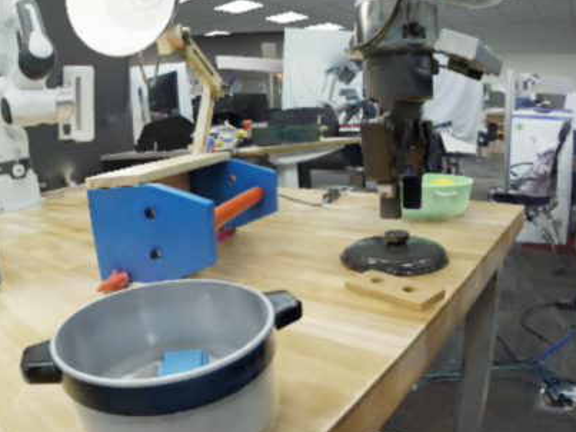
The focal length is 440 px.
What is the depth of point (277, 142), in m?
1.547
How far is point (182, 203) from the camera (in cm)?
38.3
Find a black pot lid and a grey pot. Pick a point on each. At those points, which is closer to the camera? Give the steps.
Black pot lid: at (362, 255), depth ≈ 46.5 cm
Grey pot: at (113, 348), depth ≈ 25.1 cm
Comparison: 25.1 < 46.5
Answer: grey pot
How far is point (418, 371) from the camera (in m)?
0.329
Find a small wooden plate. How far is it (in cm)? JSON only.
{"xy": [396, 286], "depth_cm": 39.2}
